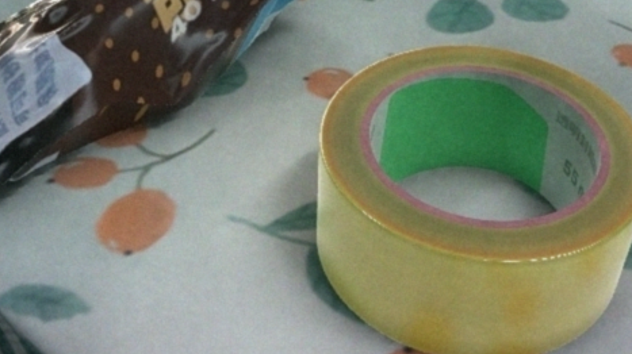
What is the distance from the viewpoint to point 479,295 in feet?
0.860

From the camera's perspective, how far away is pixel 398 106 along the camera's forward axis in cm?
31.6

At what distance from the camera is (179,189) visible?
0.335 m

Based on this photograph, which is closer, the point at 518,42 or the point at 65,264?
the point at 65,264

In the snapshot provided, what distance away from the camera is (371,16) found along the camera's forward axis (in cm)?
42.5

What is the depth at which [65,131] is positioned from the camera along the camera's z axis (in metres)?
0.325

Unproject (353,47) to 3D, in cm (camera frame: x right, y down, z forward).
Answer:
(1.7, -5.7, 40.7)

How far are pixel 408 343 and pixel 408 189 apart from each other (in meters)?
0.071

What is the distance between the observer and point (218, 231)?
0.321 m

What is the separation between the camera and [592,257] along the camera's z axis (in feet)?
0.854

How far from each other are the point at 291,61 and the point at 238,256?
0.115m

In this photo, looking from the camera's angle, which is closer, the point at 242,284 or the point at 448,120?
the point at 242,284

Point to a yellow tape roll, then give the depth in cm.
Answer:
(513,312), 26.7 cm

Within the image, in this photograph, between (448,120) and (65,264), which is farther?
(448,120)

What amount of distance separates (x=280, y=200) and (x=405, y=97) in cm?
5.9

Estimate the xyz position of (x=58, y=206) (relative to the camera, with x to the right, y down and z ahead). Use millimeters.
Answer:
(-89, 10, 326)

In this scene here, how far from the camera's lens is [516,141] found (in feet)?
1.092

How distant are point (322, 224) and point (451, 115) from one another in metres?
0.068

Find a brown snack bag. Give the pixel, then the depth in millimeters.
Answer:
(157,30), 351 millimeters
